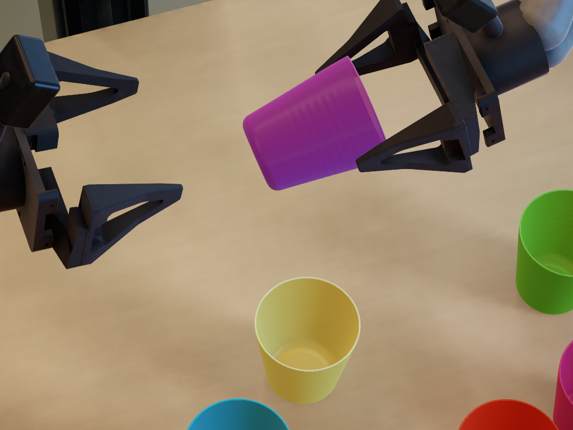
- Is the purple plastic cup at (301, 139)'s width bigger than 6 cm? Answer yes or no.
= Yes.
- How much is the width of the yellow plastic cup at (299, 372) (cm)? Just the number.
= 7.8
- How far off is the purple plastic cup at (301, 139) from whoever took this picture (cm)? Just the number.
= 104.4
